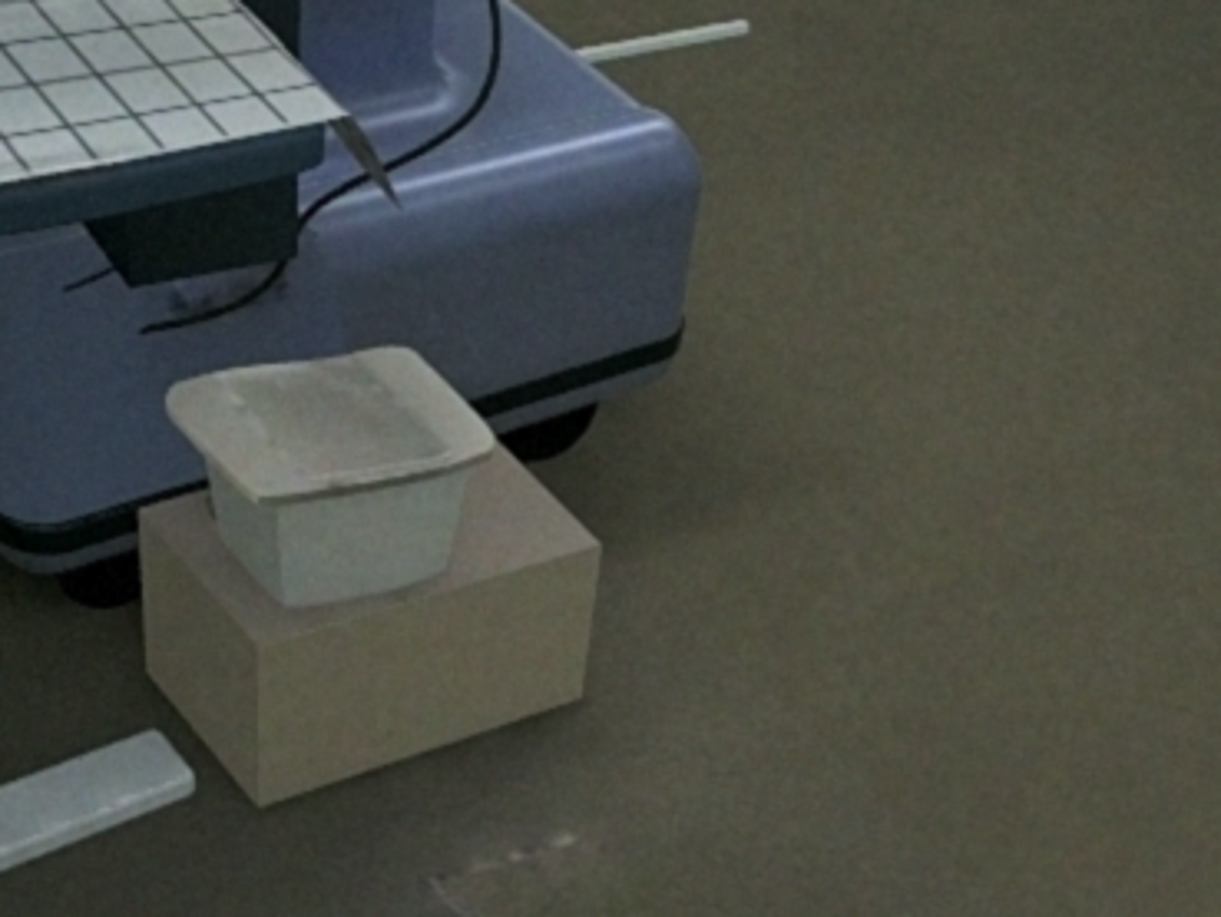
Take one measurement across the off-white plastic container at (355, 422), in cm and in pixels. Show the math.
Actual size ≈ 22.2 cm
Edges: (195, 446), (469, 406)
Size in the image = √((469 − 195)² + (446 − 406)²) = 277 px
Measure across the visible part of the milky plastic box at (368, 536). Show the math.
Actual size ≈ 19.0 cm
Edges: (218, 531), (452, 540)
Size in the image = √((452 − 218)² + (540 − 531)²) = 234 px
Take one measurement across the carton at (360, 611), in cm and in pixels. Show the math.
Actual size ≈ 41.7 cm
Edges: (149, 672), (601, 542)
Size in the image = √((601 − 149)² + (672 − 542)²) = 470 px
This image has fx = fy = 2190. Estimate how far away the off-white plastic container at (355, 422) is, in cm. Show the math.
Depth = focal length × actual size ÷ size in the image = 2190 × 22.2 ÷ 277 = 175.5 cm
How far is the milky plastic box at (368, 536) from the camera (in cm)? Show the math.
Depth = focal length × actual size ÷ size in the image = 2190 × 19.0 ÷ 234 = 177.8 cm
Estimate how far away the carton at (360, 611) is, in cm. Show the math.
Depth = focal length × actual size ÷ size in the image = 2190 × 41.7 ÷ 470 = 194.3 cm
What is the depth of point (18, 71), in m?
1.276
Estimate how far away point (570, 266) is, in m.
2.035
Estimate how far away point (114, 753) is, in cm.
185.9
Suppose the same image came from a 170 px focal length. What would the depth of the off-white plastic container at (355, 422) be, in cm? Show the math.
Depth = focal length × actual size ÷ size in the image = 170 × 22.2 ÷ 277 = 13.6 cm
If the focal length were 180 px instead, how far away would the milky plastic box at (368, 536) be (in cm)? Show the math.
Depth = focal length × actual size ÷ size in the image = 180 × 19.0 ÷ 234 = 14.6 cm
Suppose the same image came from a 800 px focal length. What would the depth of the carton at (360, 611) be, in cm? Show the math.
Depth = focal length × actual size ÷ size in the image = 800 × 41.7 ÷ 470 = 71.0 cm
